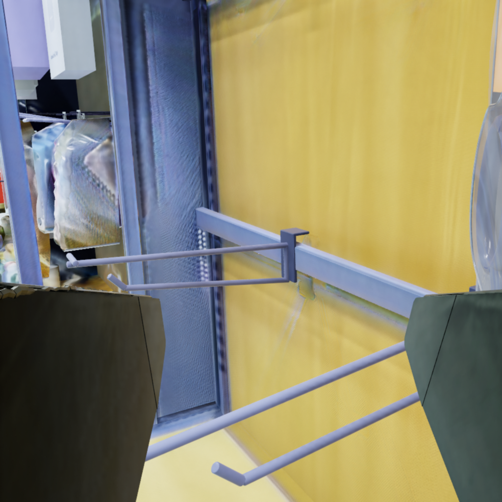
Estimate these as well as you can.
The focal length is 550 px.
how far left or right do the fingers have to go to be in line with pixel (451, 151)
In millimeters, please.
That's 150 millimetres to the right.
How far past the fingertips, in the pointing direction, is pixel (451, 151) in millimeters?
Roughly 318 millimetres ahead of the tips.
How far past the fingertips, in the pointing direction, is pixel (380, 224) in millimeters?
Roughly 359 millimetres ahead of the tips.
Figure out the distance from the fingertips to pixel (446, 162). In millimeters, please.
I estimate 377 millimetres.
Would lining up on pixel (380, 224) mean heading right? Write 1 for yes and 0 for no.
1
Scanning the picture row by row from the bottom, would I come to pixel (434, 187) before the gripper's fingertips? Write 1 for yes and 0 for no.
0.
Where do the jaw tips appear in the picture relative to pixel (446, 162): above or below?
In the picture, the jaw tips are below pixel (446, 162).
